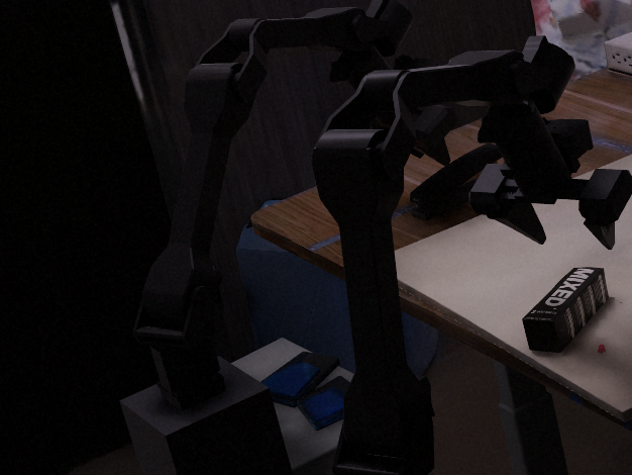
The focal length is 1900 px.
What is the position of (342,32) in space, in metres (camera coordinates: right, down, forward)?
(0.035, -0.263, 2.452)

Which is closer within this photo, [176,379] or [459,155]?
[176,379]

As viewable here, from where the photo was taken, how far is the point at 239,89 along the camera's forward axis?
2.28m

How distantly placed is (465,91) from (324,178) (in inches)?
8.03

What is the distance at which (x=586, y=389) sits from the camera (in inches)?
80.17

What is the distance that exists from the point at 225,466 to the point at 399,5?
69.4cm

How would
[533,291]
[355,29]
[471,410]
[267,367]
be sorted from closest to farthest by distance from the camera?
[533,291]
[355,29]
[267,367]
[471,410]

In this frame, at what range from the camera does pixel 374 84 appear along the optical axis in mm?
1814

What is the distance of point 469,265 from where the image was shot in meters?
2.42

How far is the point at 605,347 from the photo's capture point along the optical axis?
211.3cm

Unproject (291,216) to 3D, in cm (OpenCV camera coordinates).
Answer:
(-3.6, -3.0, 277.0)

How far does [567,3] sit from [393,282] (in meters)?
1.38

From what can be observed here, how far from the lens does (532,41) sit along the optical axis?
2036 millimetres

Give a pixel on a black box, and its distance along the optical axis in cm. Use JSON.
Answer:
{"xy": [585, 285], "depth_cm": 217.7}

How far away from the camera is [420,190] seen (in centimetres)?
263.1

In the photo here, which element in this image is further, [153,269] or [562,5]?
[562,5]

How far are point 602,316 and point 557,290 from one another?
0.196ft

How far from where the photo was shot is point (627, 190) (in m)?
2.02
